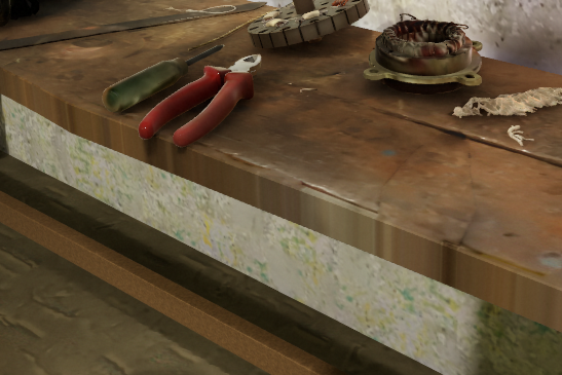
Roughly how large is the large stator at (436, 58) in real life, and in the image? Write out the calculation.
Real size ≈ 10.0 cm
Edges: (375, 47), (480, 66)
Size in pixels = √((480 − 375)² + (66 − 47)²) = 107 px
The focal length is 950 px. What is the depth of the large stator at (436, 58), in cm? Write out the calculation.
Depth = focal length × real size ÷ size in pixels = 950 × 10.0 ÷ 107 = 88.8 cm
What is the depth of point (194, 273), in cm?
145.7
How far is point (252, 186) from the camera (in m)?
0.751
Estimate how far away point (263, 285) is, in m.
1.424
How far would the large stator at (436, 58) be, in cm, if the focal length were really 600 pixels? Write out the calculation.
Depth = focal length × real size ÷ size in pixels = 600 × 10.0 ÷ 107 = 56.1 cm
